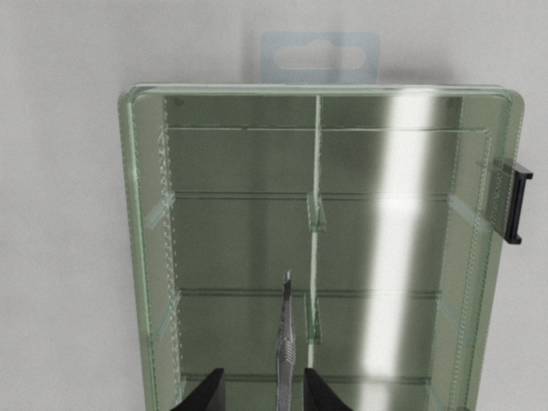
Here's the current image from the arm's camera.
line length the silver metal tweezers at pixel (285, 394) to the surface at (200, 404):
7.4 centimeters
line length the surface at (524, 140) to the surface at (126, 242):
18.2 centimeters
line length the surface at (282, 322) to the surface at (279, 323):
0.9 centimeters
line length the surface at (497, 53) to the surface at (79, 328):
22.7 centimeters
